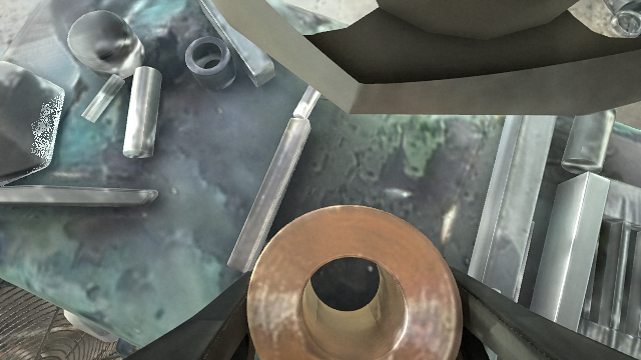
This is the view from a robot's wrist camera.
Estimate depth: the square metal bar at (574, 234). 129 millimetres from the camera.
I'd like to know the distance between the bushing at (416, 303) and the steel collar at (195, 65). About 129 millimetres.
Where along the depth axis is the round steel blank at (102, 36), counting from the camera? About 152 millimetres.
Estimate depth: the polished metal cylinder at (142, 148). About 149 millimetres.
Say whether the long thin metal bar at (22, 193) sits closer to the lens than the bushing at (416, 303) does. No
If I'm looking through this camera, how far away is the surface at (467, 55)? Its depth is about 24 millimetres.
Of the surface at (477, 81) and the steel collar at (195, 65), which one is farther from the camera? I think the steel collar at (195, 65).
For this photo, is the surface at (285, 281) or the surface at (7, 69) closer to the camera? Pretty sure it's the surface at (285, 281).
